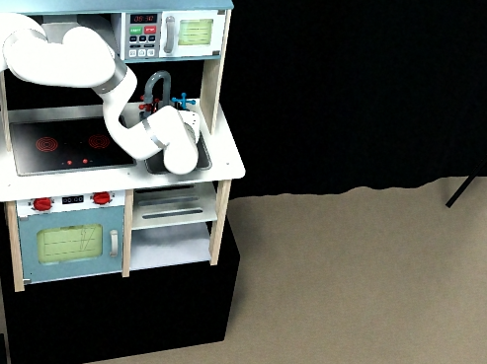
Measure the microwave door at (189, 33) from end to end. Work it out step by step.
Real span: about 14.4 cm
Edge pixels: (160, 34), (223, 32)
Span in the image = sqrt((223 - 160)^2 + (34 - 32)^2) = 63 px
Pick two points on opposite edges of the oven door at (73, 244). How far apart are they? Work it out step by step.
Real span: about 24.6 cm
Edge pixels: (20, 250), (122, 239)
Span in the image = sqrt((122 - 20)^2 + (250 - 239)^2) = 103 px
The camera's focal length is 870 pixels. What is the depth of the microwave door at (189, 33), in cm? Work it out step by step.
Distance from the camera = focal length * real span / span in the image = 870 * 14.4 / 63 = 198.9 cm
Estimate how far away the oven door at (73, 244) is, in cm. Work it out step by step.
Distance from the camera = focal length * real span / span in the image = 870 * 24.6 / 103 = 207.8 cm
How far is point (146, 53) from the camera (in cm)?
197.8
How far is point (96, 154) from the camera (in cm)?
210.5
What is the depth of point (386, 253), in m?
3.186
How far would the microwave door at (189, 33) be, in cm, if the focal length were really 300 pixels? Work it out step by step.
Distance from the camera = focal length * real span / span in the image = 300 * 14.4 / 63 = 68.6 cm
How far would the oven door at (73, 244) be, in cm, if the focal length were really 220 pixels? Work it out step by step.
Distance from the camera = focal length * real span / span in the image = 220 * 24.6 / 103 = 52.5 cm
